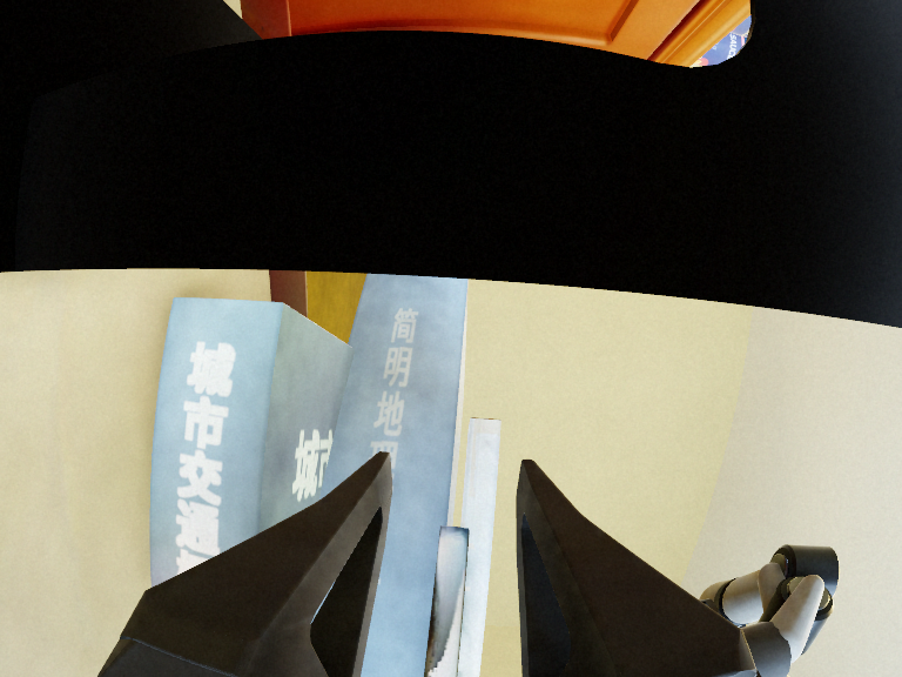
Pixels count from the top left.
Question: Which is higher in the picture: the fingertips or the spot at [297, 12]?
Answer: The spot at [297, 12] is higher in the picture.

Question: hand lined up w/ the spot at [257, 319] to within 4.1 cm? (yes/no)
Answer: No

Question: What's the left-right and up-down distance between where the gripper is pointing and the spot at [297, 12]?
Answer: Translate 17.0 cm to the left and 22.6 cm up.

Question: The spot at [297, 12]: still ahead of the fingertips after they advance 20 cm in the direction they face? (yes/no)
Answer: Yes

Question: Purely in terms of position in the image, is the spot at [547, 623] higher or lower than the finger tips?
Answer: In the image, the spot at [547, 623] appears lower than the finger tips.

